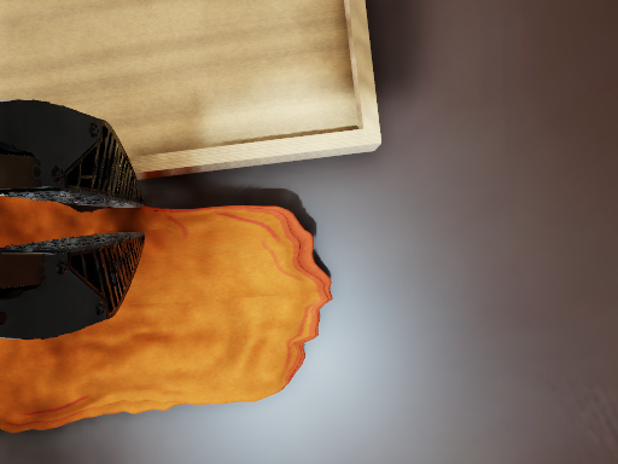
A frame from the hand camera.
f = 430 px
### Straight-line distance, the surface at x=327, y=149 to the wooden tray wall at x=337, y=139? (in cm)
Approximately 0.7 cm.

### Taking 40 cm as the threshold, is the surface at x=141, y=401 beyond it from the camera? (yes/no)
no

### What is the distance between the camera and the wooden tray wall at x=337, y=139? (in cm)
I'd estimate 21.5 cm.

